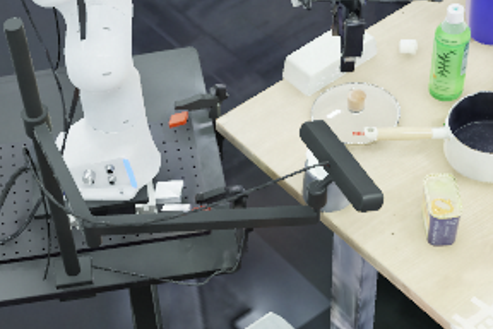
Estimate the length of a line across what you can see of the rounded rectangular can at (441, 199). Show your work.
Actual span ≈ 12.9 cm
Opposite edges: (441, 173), (441, 246)
Span in the image = 246 - 173 = 73 px
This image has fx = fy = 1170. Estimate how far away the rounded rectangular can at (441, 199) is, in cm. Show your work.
Distance = focal length * actual span / span in the image = 1170 * 12.9 / 73 = 206.8 cm
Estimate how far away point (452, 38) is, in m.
2.15
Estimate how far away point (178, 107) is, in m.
2.33
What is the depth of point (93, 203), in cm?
218.3
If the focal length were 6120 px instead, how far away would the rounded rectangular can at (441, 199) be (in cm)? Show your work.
Distance = focal length * actual span / span in the image = 6120 * 12.9 / 73 = 1081.5 cm
